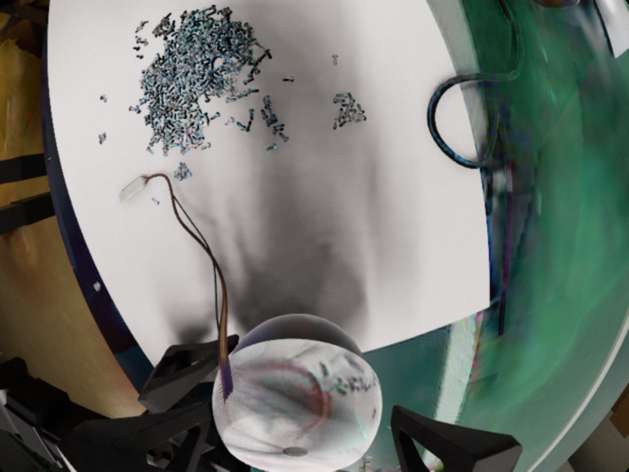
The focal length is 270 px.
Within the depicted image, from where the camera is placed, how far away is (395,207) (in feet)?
0.598

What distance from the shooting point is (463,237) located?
0.618 feet

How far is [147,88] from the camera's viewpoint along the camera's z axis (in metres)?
0.154

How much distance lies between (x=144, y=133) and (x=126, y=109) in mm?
29

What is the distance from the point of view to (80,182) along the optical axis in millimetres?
174

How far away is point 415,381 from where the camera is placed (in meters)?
0.238

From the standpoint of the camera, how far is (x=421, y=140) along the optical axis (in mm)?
168

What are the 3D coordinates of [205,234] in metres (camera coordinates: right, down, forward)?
(-0.081, -0.001, 0.189)

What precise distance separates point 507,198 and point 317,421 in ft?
0.707

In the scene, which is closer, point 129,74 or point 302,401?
point 302,401

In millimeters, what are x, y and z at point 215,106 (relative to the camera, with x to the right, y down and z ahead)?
(-68, -89, 161)

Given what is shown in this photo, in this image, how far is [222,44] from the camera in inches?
5.77

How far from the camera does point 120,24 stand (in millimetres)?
134

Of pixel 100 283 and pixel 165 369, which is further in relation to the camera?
pixel 100 283

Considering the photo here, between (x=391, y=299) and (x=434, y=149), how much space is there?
119mm

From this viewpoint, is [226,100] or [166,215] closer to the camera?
[226,100]

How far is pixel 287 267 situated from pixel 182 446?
13.8cm
